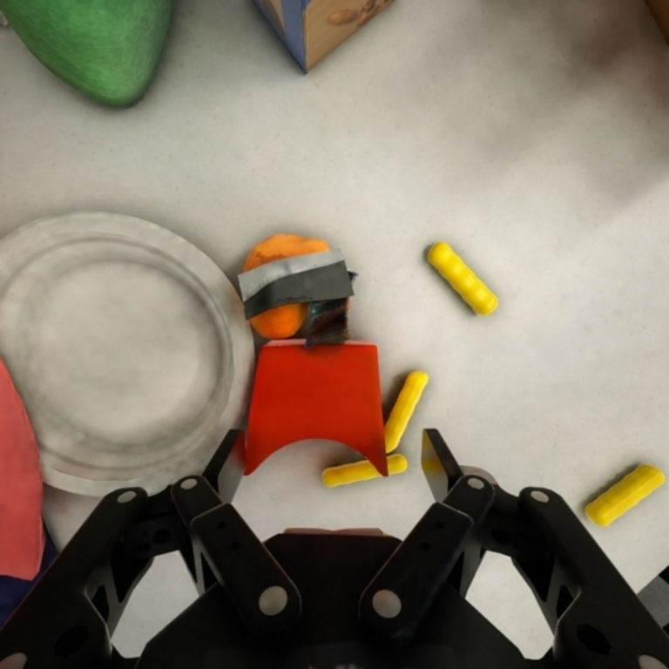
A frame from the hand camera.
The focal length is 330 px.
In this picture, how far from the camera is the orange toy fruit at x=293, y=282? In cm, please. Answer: Roughly 14.2 centimetres
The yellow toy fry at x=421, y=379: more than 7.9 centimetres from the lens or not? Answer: Yes
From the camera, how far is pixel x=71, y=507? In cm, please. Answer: Roughly 20.3 centimetres
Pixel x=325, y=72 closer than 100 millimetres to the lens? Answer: No
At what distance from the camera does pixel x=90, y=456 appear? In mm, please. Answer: Roughly 189 millimetres
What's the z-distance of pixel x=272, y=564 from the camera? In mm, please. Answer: Roughly 81 millimetres
